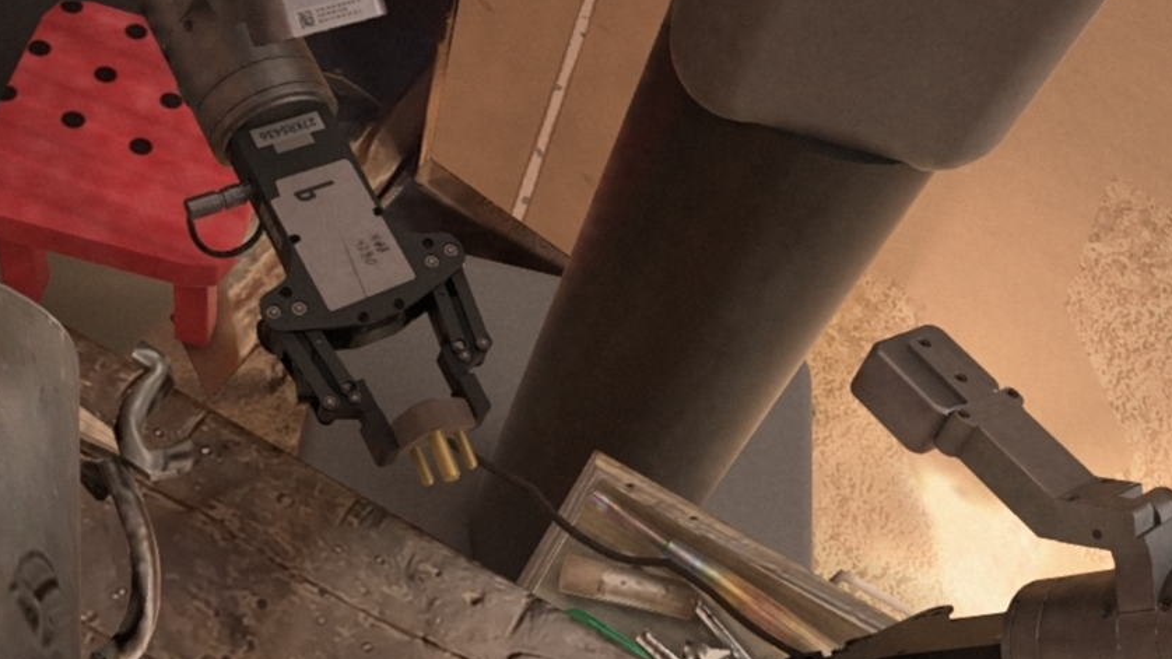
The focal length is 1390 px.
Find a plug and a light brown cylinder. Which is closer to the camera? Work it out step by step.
Plug: pixel (421, 424), depth ≈ 54.2 cm
Light brown cylinder: pixel (644, 588), depth ≈ 71.3 cm
Comparison: 54.2 < 71.3
Closer to the camera: plug
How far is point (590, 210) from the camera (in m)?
0.856
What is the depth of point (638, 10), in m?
1.747
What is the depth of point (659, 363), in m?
0.852
